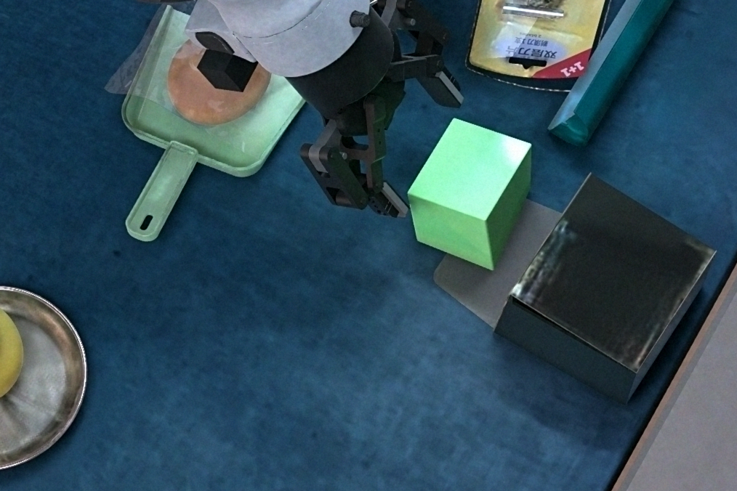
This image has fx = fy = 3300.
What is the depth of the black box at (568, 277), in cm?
239.0
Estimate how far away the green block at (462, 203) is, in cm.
246.2
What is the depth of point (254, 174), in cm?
237.4
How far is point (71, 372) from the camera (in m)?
2.317
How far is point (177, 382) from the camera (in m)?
2.316
